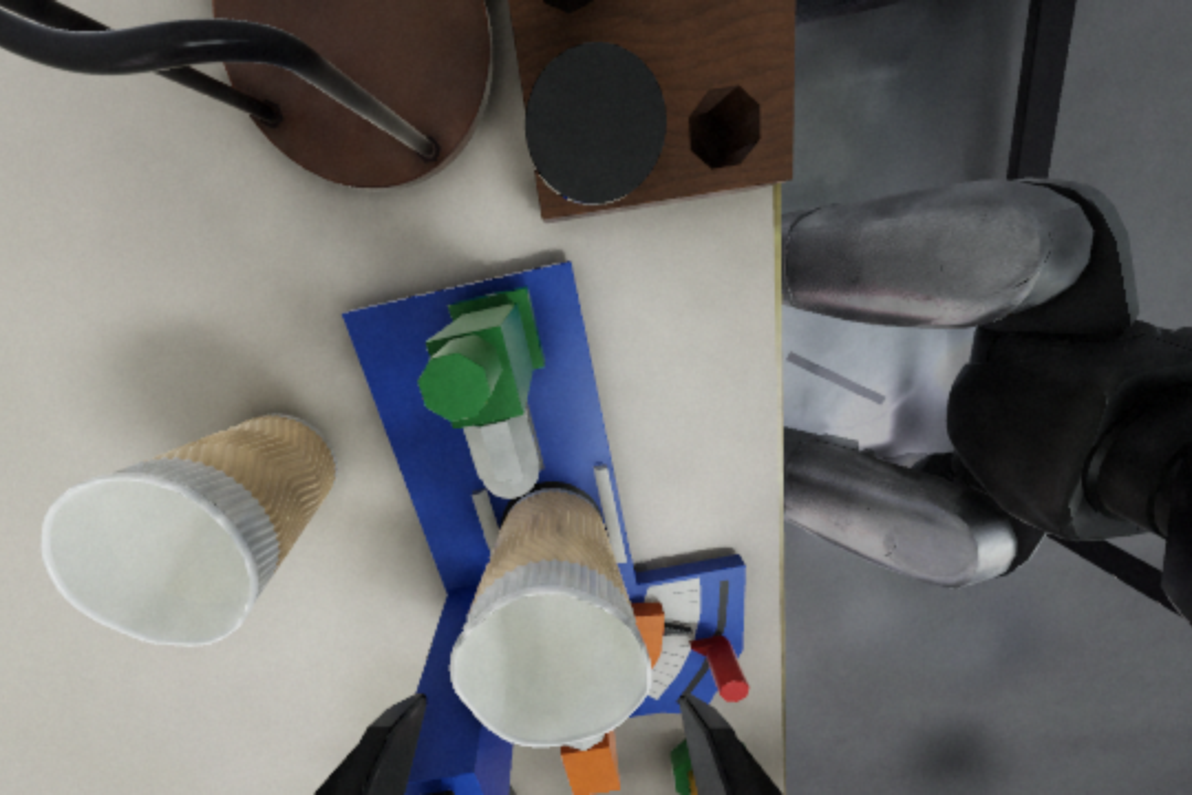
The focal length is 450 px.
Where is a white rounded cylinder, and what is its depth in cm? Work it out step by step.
Position in the image: (515, 449)
Endpoints: (475, 466), (536, 451)
Size in pixels = sqrt((536 - 475)**2 + (466 - 451)**2) = 63 px
Actual size ~ 2.2 cm
Depth = focal length * actual size / size in pixels = 450 * 2.2 / 63 = 15.7 cm
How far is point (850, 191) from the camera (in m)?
0.911
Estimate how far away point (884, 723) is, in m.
1.403
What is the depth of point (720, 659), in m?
0.250
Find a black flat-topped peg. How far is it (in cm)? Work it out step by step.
Position in the image: (608, 96)
Endpoints: (525, 123), (666, 123)
Size in pixels = 666 - 525 = 141 px
Actual size ~ 4.0 cm
Depth = focal length * actual size / size in pixels = 450 * 4.0 / 141 = 12.8 cm
